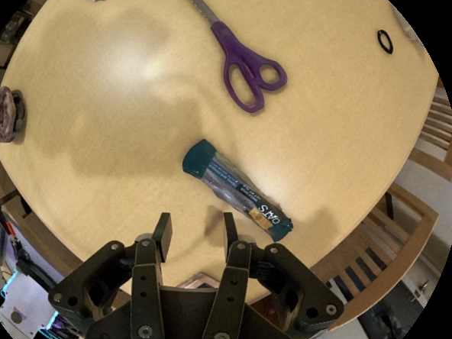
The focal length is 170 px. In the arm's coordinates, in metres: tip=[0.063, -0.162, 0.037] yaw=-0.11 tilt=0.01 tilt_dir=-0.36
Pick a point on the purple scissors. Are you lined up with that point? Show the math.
Purple scissors: at (222, 37)
Where the gripper would land: (200, 187)
Error right in the picture ≈ 0.026 m
Error up in the picture ≈ 0.179 m
Picture right, in the arm's axes = (cos(yaw), sin(yaw)) = (cos(-0.11), sin(-0.11)) = (0.994, -0.110)
Picture up, in the arm's axes = (-sin(yaw), cos(yaw)) = (0.110, 0.994)
Move = error right * picture right + error up * picture up = 0.026 * (0.994, -0.110) + 0.179 * (0.110, 0.994) = (0.046, 0.175) m
Target = tip + move = (0.063, -0.162) + (0.046, 0.175) = (0.109, 0.013) m
Distance to move = sqrt(0.046^2 + 0.175^2) = 0.181 m
Lined up (within 0.02 m)? 0.181 >= 0.02, so no
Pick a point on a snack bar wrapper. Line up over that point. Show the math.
Snack bar wrapper: at (278, 225)
Where the gripper would land: (200, 187)
Error right in the picture ≈ 0.098 m
Error up in the picture ≈ -0.041 m
Picture right, in the arm's axes = (cos(yaw), sin(yaw)) = (cos(-0.11), sin(-0.11)) = (0.994, -0.110)
Picture up, in the arm's axes = (-sin(yaw), cos(yaw)) = (0.110, 0.994)
Move = error right * picture right + error up * picture up = 0.098 * (0.994, -0.110) + (-0.041) * (0.110, 0.994) = (0.093, -0.052) m
Target = tip + move = (0.063, -0.162) + (0.093, -0.052) = (0.156, -0.214) m
Distance to move = sqrt(0.093^2 + (-0.052)^2) = 0.107 m
Lined up before moving (within 0.02 m)? 0.107 >= 0.02, so no
